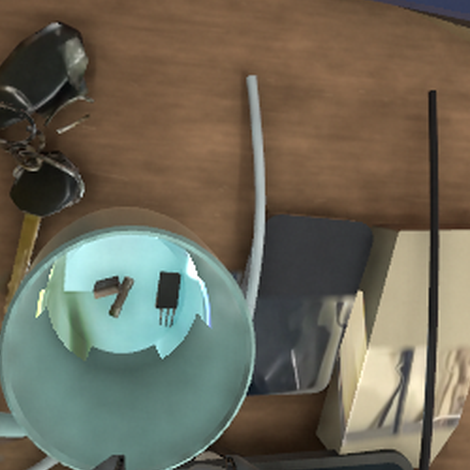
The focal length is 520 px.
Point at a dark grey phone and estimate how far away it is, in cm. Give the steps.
Location: (324, 288)
Edges: (299, 392), (321, 216)
Span in the image = √((321 - 299)² + (392 - 216)²) = 177 px
Physical span ≈ 8.8 cm
Distance from the camera = focal length · physical span / span in the image = 520 · 8.8 / 177 = 25.9 cm
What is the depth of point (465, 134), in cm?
27.6
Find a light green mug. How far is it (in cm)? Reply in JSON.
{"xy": [187, 376], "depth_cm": 22.5}
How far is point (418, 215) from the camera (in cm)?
27.5
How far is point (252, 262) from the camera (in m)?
0.251
